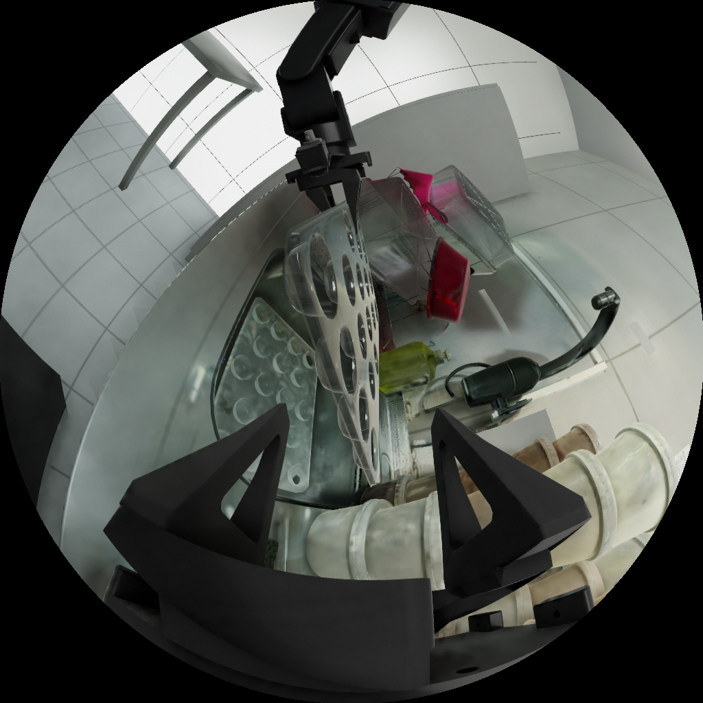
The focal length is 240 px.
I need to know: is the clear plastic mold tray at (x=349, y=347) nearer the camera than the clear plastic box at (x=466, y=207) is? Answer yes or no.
Yes
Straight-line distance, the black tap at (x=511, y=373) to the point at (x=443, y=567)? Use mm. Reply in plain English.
Straight-line distance, the black tap at (x=511, y=373) to the point at (x=443, y=567): 413 millimetres.
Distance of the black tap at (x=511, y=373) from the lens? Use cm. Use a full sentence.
Seen from the camera, the black tap at (x=511, y=373) lies at a depth of 38.4 centimetres.
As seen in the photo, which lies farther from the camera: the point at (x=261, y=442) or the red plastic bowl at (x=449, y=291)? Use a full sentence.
Out of the point at (x=261, y=442) and the red plastic bowl at (x=449, y=291), the one further from the camera is the red plastic bowl at (x=449, y=291).
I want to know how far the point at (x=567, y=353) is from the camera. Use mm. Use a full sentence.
Relative to the camera, the point at (x=567, y=353) sits at a depth of 368 millimetres.
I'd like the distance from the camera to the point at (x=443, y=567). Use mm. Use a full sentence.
The point at (x=443, y=567) sits 66 millimetres from the camera.
